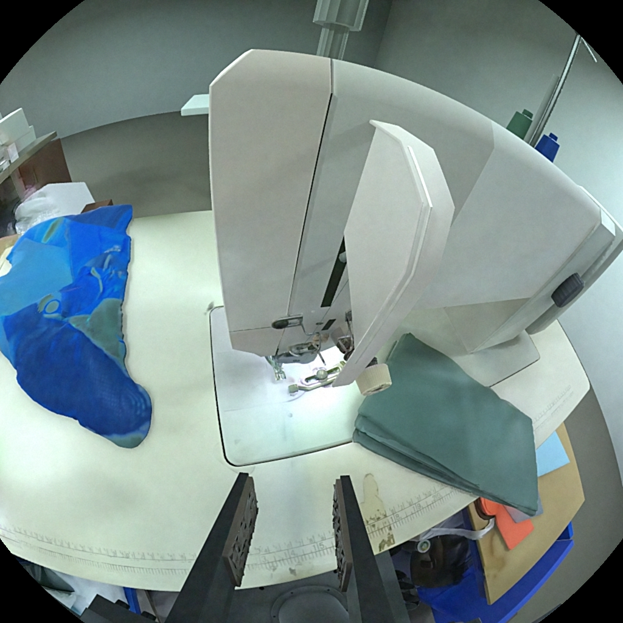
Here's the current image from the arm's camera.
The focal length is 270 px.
Euclidean distance the surface at x=383, y=249 to the tan board at pixel x=554, y=488 (centimetres) = 89.0
the tan board at pixel x=554, y=488 compared to the surface at x=221, y=177, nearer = surface at x=221, y=177
camera depth of the surface at x=529, y=168 (centimetres) = 8.1
the surface at x=270, y=240 z-depth (centimetres) = 9.0
the surface at x=383, y=249 distance from lens (centimetres) = 6.8
the surface at x=103, y=297 depth (from camera) (centimetres) = 25.7
the surface at x=221, y=177 to the surface at x=103, y=297 dist (centimetres) = 30.1
foreground pick, the surface at x=470, y=255 vs the surface at x=218, y=148 = surface at x=218, y=148
